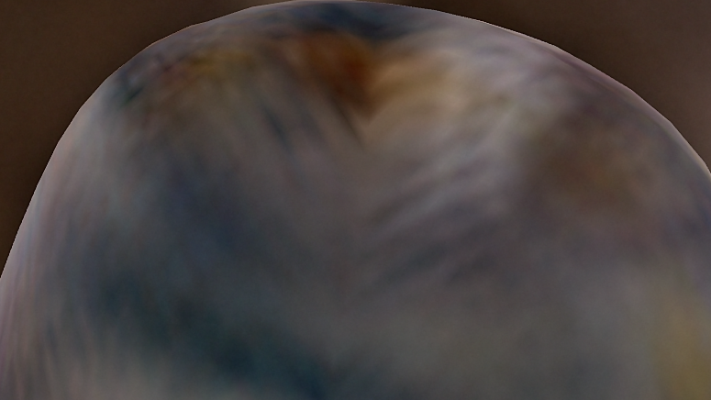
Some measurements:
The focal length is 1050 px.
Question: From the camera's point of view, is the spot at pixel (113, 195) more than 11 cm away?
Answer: no

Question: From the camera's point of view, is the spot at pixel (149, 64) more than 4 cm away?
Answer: yes

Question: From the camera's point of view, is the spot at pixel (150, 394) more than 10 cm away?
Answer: no

